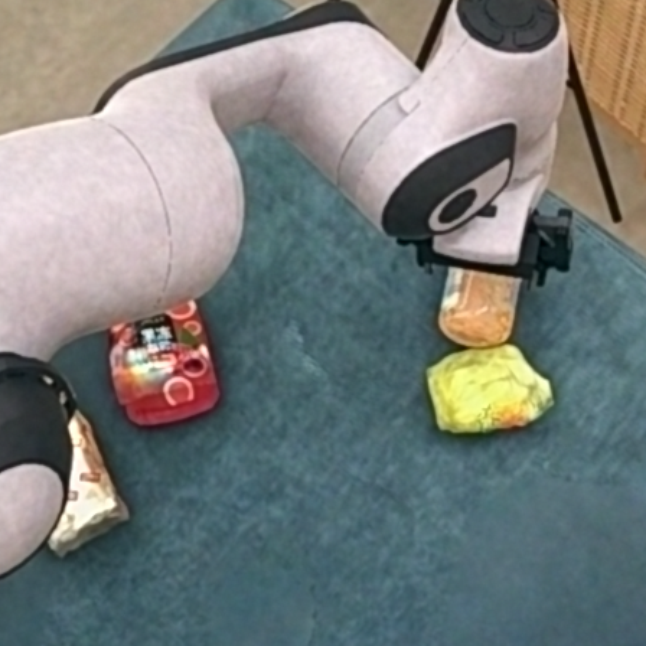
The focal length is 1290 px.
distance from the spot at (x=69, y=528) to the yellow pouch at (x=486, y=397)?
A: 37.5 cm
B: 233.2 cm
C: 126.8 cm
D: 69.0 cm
A
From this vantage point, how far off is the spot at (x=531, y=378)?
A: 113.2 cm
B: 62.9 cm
A
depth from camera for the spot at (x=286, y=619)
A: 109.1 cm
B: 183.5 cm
A
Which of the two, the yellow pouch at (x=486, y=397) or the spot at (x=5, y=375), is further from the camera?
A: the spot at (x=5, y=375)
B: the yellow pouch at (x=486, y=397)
B
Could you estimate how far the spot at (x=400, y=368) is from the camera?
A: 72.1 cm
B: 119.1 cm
B
